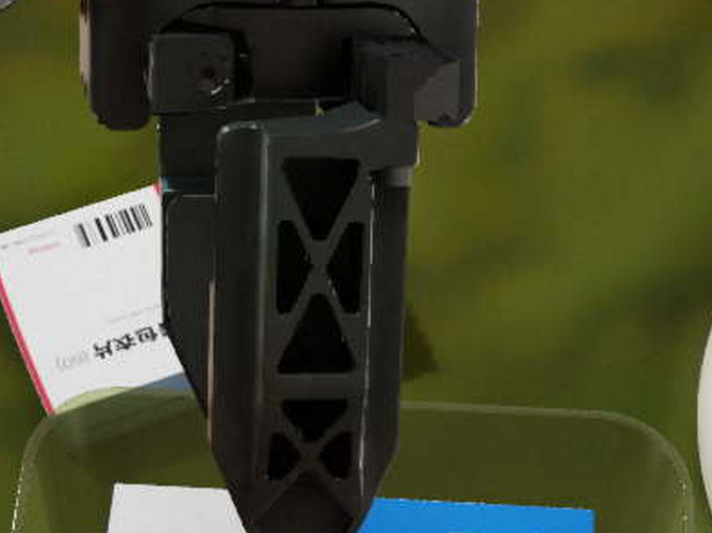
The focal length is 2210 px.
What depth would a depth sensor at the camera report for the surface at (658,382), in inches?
27.0
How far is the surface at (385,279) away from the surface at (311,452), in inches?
1.1
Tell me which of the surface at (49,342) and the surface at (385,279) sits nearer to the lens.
surface at (385,279)
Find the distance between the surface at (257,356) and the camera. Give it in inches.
13.0
